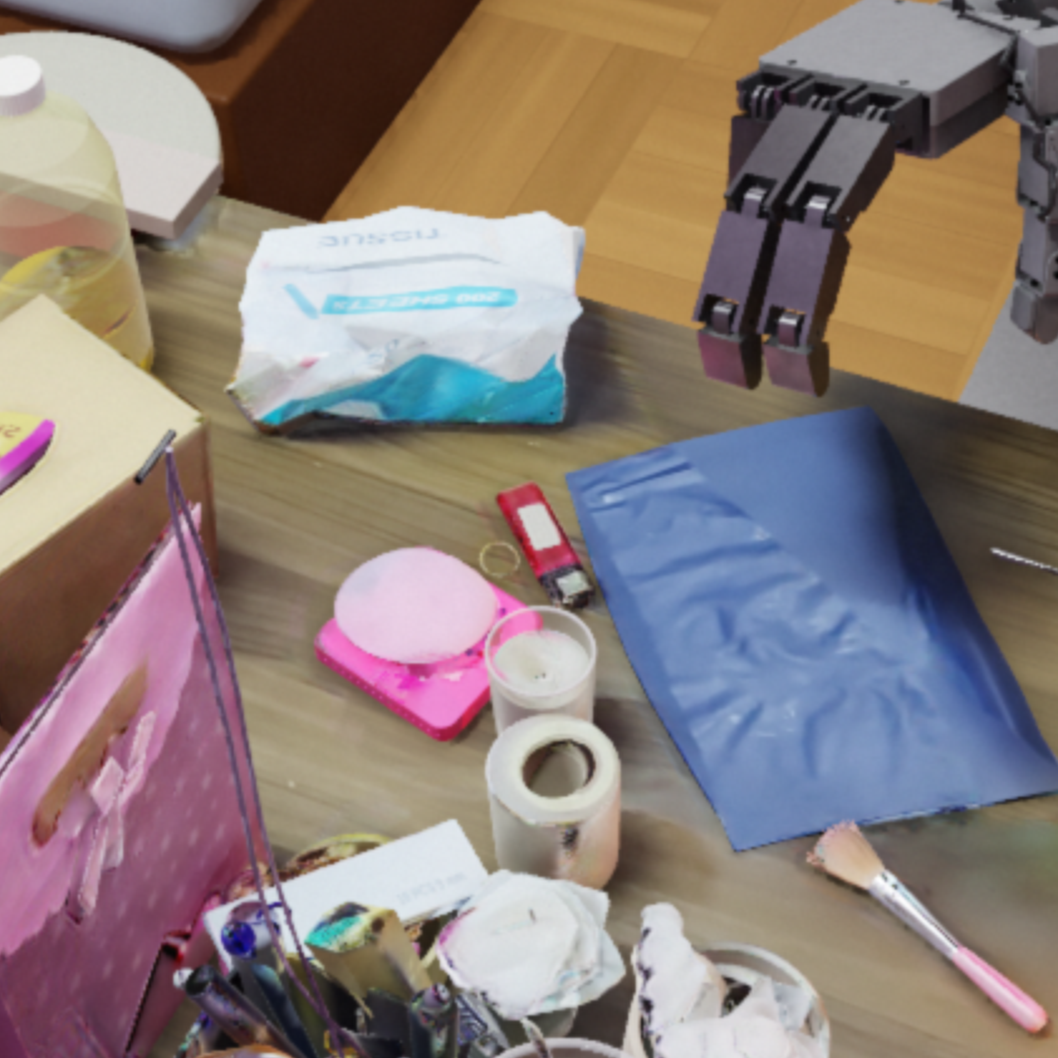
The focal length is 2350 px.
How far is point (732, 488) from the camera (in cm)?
123.4
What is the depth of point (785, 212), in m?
1.042
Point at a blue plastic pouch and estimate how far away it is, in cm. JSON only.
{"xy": [823, 684], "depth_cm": 113.5}
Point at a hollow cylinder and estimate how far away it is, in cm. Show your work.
Pixel: (564, 757)
Opposite edges: (490, 801), (620, 801)
Size in the image = 620 - 490 = 130 px
True size ~ 5.8 cm
Depth = focal length * true size / size in the image = 2350 * 5.8 / 130 = 104.8 cm
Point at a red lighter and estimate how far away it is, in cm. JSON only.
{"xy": [569, 576], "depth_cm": 119.5}
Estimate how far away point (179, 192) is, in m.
1.405
